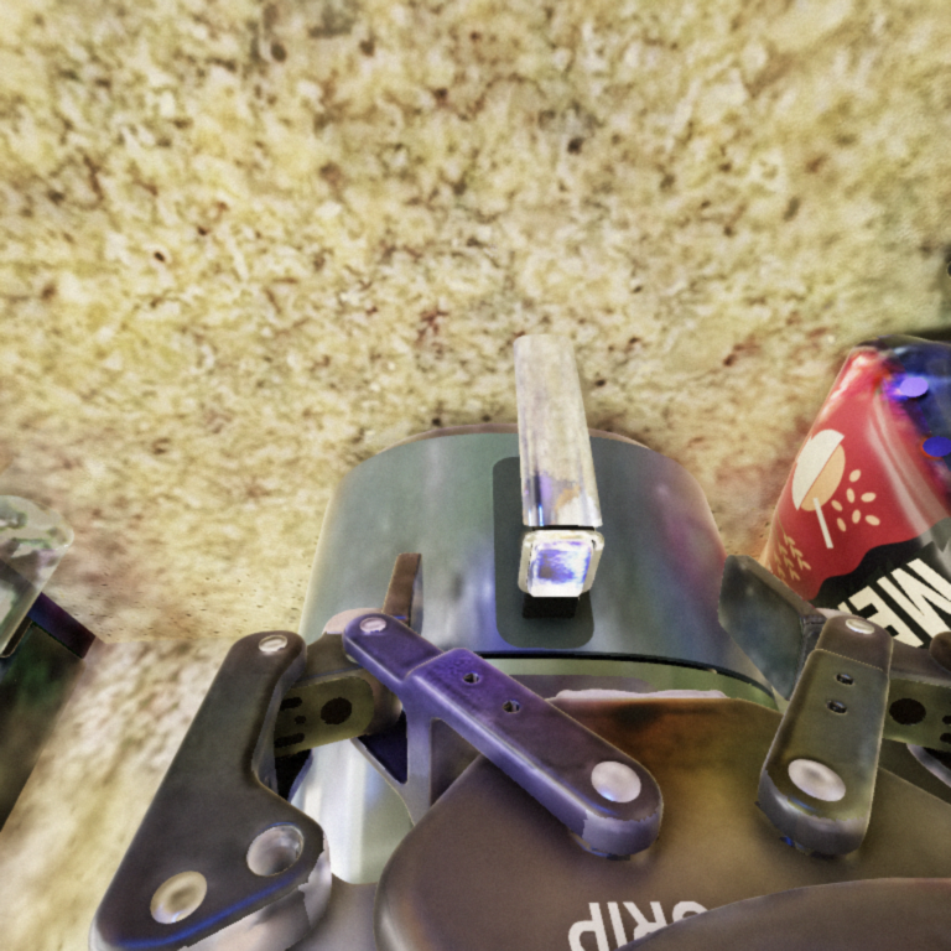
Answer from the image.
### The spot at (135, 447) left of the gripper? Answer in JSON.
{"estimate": true}

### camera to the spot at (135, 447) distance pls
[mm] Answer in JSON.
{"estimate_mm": 386}

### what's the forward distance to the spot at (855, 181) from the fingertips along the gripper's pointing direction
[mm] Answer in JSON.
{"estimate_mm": 130}

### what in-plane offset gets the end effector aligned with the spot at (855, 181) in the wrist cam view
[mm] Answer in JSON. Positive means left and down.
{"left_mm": -156, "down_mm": -137}

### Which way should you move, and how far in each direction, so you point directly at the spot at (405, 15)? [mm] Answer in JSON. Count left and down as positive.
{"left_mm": 54, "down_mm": -190}

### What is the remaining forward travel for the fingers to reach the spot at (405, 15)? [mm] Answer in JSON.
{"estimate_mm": 104}

